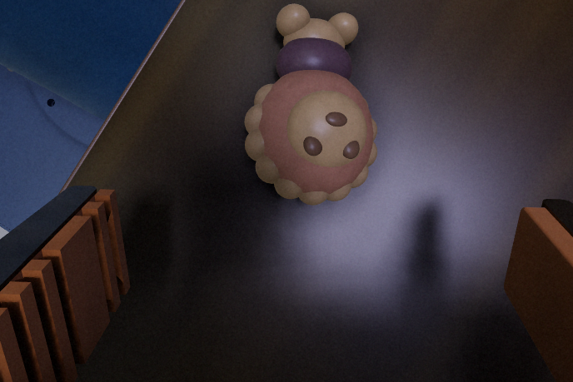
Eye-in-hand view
The straight-line distance between the gripper tips and the lion toy located at (321, 160) is 2.8 centimeters.
In the wrist camera image, pointing straight at the spot at pixel (545, 67) requires the gripper to move up.
In the pointing direction, the distance still to close between the jaws and the spot at pixel (495, 156) is 4.8 centimeters.
